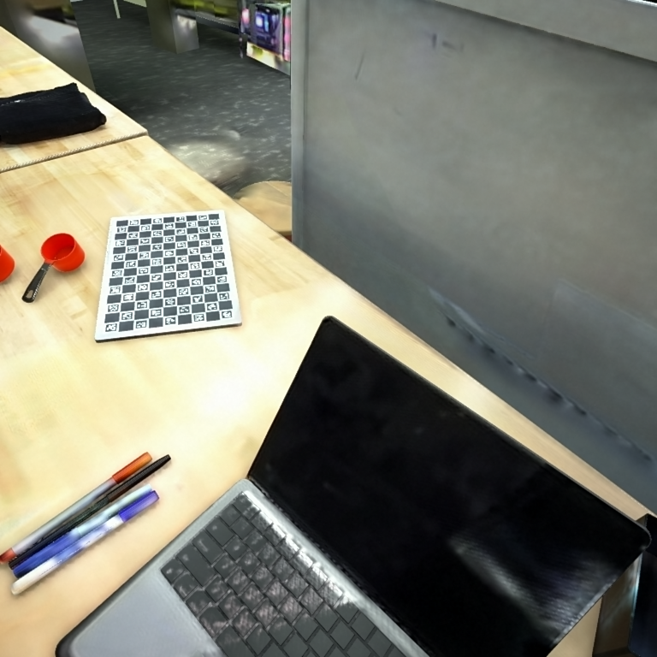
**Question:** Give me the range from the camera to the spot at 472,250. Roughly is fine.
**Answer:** 72 centimetres

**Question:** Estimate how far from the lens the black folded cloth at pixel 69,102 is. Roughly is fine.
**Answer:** 104 centimetres

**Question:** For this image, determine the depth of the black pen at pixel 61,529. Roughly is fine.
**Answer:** 44 centimetres

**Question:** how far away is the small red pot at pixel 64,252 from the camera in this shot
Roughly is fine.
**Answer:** 72 centimetres

